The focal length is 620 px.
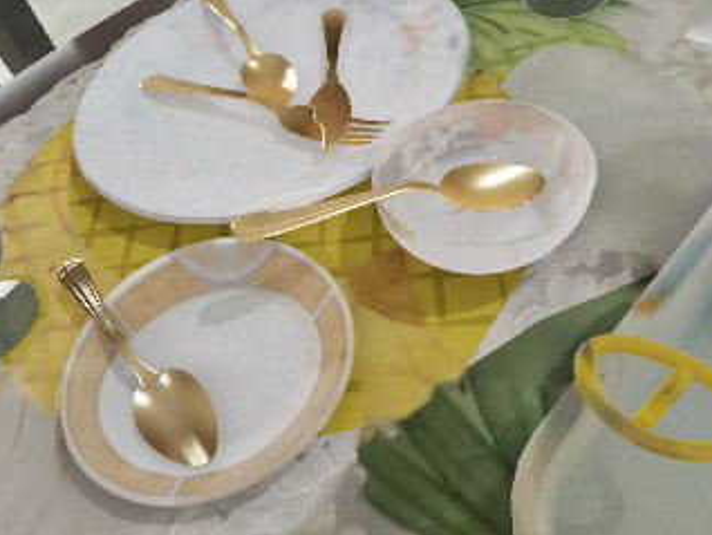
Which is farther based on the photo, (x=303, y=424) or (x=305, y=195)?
(x=305, y=195)

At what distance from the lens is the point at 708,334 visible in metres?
0.247

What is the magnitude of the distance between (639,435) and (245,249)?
0.208 metres

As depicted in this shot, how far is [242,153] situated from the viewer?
389 mm

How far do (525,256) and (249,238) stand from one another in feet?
0.389

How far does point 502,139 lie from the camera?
334 mm

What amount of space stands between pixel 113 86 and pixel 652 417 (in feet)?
1.338

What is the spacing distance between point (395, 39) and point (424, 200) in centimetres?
15.2

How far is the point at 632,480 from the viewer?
216 millimetres

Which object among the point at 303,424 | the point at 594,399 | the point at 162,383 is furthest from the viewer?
the point at 162,383

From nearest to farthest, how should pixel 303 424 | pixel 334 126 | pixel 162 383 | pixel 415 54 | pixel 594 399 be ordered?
pixel 594 399 < pixel 303 424 < pixel 162 383 < pixel 334 126 < pixel 415 54

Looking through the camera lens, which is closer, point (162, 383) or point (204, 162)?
point (162, 383)

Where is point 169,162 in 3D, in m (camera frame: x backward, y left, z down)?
(-0.393, 0.121, -0.066)

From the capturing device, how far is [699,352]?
243mm

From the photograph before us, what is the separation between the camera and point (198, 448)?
0.842 ft

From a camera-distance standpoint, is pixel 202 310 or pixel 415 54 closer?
pixel 202 310

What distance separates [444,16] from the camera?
0.416 meters

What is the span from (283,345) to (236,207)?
3.55 inches

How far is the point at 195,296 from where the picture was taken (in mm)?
318

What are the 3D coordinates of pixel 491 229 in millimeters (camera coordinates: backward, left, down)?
(-317, -66, -18)

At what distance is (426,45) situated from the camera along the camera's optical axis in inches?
16.17

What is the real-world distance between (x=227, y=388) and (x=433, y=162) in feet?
0.529

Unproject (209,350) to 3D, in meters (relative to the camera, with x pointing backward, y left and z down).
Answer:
(-0.296, 0.073, 0.041)
